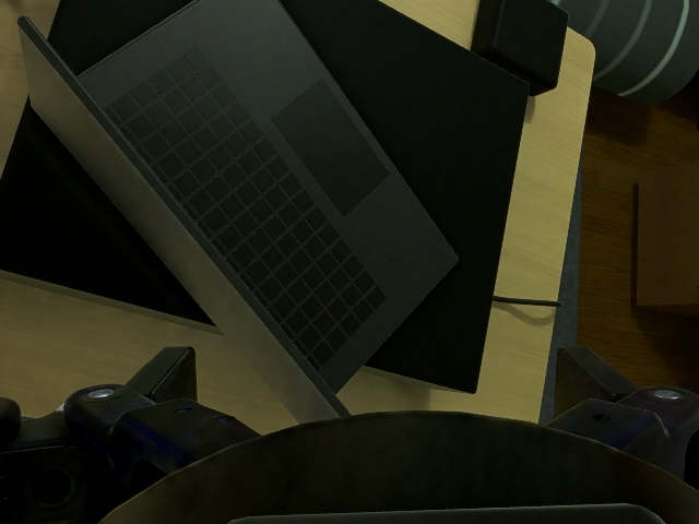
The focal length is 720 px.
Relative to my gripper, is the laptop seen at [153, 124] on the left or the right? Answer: left
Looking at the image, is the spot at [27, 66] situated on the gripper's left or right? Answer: left
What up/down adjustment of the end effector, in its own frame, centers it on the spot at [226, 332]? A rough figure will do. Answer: down by 8 cm
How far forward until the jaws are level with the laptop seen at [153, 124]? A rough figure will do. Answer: approximately 40 cm
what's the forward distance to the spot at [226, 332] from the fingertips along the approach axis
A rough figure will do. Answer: approximately 36 cm
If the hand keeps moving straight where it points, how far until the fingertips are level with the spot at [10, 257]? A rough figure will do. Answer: approximately 34 cm
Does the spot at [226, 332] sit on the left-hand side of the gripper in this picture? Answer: yes
